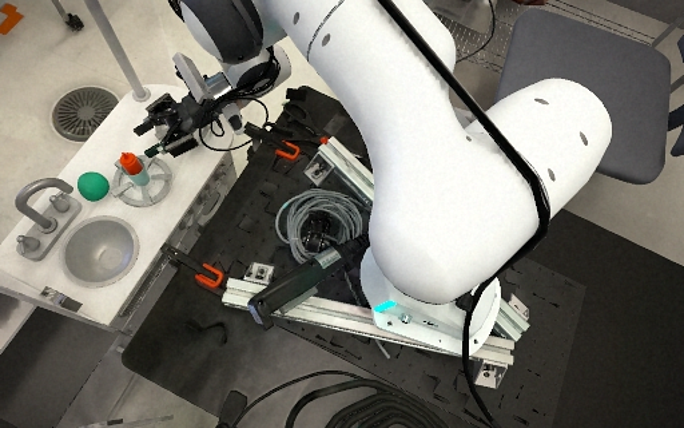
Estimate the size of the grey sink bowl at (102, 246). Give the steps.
Physical size ≈ 16.4 cm
Edges: (60, 251), (138, 251)
Size in pixels = 138 − 60 = 78 px
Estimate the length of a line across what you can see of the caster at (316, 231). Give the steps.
Physical size ≈ 6.8 cm
Edges: (311, 252), (321, 212)
Size in pixels = √((321 − 311)² + (252 − 212)²) = 41 px
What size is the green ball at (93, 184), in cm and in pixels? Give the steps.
Physical size ≈ 6.8 cm
Edges: (93, 171), (93, 201)
Size in pixels = 201 − 171 = 30 px
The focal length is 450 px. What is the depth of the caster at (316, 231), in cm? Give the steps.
Distance from the camera = focal length × physical size ÷ size in pixels = 450 × 6.8 ÷ 41 = 74.6 cm
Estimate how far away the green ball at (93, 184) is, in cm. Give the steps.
Distance from the camera = focal length × physical size ÷ size in pixels = 450 × 6.8 ÷ 30 = 102.0 cm
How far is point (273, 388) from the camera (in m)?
0.694
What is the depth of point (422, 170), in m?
0.340
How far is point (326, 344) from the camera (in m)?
0.715
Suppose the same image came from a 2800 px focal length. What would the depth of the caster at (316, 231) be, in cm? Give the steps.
Distance from the camera = focal length × physical size ÷ size in pixels = 2800 × 6.8 ÷ 41 = 464.4 cm
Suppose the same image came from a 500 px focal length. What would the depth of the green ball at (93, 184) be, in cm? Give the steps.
Distance from the camera = focal length × physical size ÷ size in pixels = 500 × 6.8 ÷ 30 = 113.3 cm
